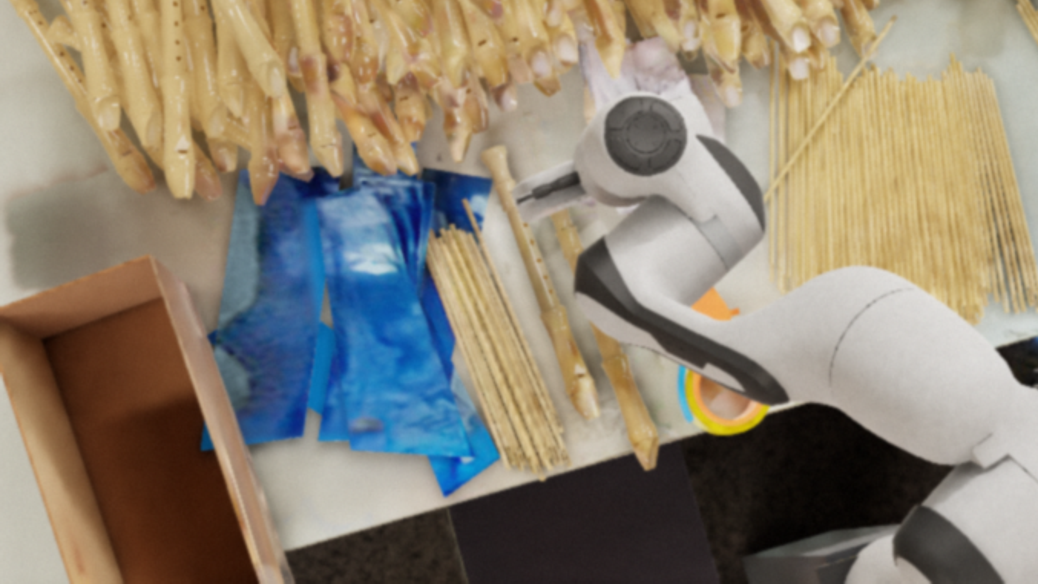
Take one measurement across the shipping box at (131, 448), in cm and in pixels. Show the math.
True span ≈ 22.2 cm
Edge pixels: (37, 481), (234, 414)
Span in pixels = √((234 - 37)² + (481 - 414)²) = 208 px
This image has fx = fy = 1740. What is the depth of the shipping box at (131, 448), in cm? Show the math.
Distance from the camera = focal length × true span / span in pixels = 1740 × 22.2 / 208 = 185.7 cm
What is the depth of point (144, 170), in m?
1.891
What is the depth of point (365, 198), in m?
1.920
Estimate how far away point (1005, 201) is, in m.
1.986
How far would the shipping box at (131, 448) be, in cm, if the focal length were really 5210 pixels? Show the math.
Distance from the camera = focal length × true span / span in pixels = 5210 × 22.2 / 208 = 556.1 cm
